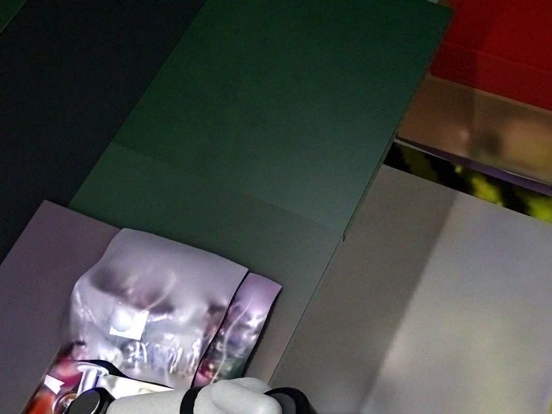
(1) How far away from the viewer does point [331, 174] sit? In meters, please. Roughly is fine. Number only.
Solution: 1.8
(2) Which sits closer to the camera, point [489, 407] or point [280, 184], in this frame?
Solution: point [280, 184]
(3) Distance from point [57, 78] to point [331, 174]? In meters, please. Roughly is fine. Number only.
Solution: 0.6
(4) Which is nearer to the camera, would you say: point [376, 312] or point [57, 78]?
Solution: point [57, 78]
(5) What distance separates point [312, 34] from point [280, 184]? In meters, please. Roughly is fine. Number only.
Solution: 0.4
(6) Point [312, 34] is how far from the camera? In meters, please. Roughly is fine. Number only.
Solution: 2.0
